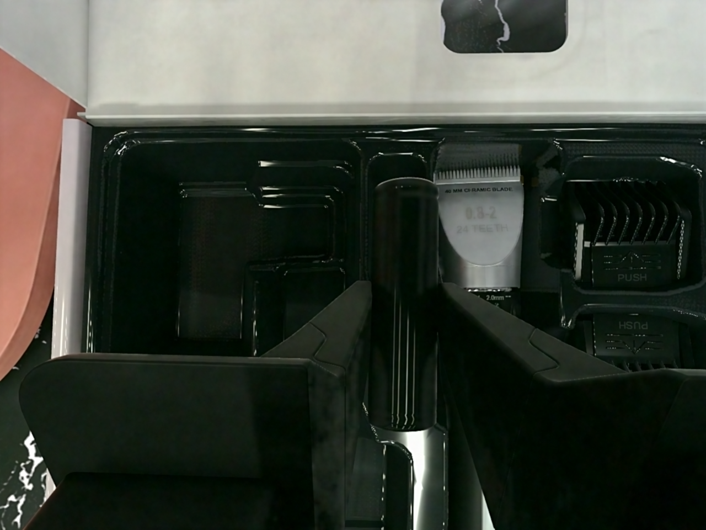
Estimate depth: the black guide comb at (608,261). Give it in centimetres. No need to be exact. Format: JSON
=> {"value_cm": 16}
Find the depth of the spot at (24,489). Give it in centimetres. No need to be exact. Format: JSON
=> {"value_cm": 21}
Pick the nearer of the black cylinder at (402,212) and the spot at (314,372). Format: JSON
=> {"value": "spot at (314,372)"}
